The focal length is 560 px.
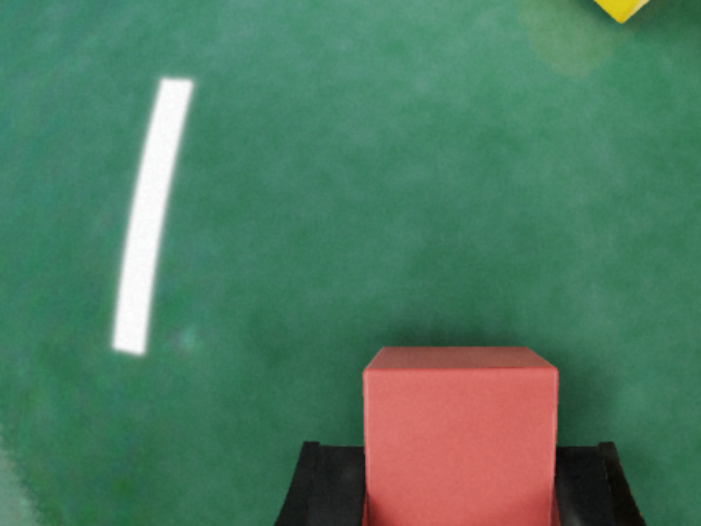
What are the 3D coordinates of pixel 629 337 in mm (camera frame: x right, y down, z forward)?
(68, 18, 124)

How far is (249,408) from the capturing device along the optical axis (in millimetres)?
139

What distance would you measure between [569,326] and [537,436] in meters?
0.042

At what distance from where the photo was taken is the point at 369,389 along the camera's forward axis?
98 mm

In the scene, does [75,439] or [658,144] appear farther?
[75,439]

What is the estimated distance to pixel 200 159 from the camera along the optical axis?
14.4 cm

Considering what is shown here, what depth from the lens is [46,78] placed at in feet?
0.505

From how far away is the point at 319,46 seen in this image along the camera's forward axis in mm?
140

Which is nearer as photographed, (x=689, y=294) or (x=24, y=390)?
(x=689, y=294)

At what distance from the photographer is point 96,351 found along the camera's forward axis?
0.147m

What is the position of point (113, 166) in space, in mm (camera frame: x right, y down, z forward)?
(-67, -28, 148)

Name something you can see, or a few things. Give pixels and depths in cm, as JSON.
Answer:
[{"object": "red block", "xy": [472, 447], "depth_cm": 9.5}]

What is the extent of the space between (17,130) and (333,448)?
139mm

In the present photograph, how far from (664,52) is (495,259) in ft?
0.242

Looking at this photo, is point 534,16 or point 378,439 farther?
point 534,16

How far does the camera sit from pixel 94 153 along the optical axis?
149 millimetres

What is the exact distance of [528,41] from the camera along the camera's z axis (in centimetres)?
13.1

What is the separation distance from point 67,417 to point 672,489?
17.2 cm
